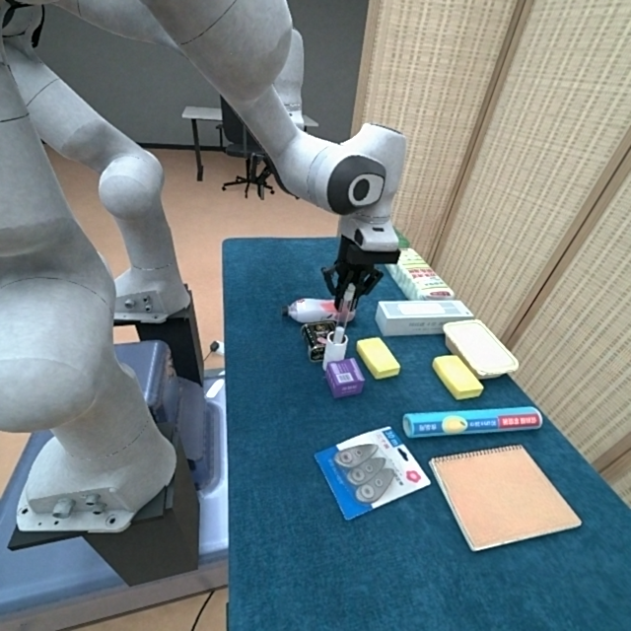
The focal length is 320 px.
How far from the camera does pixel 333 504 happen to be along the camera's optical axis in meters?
0.553

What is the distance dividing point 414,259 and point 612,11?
2.607 feet

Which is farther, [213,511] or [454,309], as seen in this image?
[454,309]

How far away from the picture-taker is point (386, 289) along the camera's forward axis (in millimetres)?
1114

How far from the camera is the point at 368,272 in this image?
65.6cm

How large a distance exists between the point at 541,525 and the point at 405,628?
290 millimetres

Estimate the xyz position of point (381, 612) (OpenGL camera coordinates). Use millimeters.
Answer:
(91, -411, -448)

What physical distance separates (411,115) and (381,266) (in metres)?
0.557

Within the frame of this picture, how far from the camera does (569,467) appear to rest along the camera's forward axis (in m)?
0.646

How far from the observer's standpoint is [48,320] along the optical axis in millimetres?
285

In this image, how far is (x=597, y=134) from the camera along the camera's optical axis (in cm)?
92.8

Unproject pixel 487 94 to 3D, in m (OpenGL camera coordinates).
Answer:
(0.619, 0.796, -1.165)

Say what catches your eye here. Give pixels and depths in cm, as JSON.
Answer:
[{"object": "clear tube", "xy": [341, 323], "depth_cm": 71.6}, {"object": "purple box", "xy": [337, 374], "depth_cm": 72.6}, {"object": "brown spiral notebook", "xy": [510, 481], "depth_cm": 60.2}, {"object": "yellow sponge", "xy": [447, 372], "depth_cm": 77.6}, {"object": "blue cylinder", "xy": [526, 422], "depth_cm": 68.0}, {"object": "white long box", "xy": [425, 316], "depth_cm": 89.5}]

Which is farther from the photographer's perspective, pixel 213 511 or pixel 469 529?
pixel 213 511

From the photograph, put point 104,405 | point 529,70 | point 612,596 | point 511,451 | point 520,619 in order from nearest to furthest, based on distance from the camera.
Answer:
1. point 104,405
2. point 520,619
3. point 612,596
4. point 511,451
5. point 529,70

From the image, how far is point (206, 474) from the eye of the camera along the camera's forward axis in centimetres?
86.7

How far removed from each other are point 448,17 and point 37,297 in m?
1.344

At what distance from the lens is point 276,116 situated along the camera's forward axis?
46.3cm
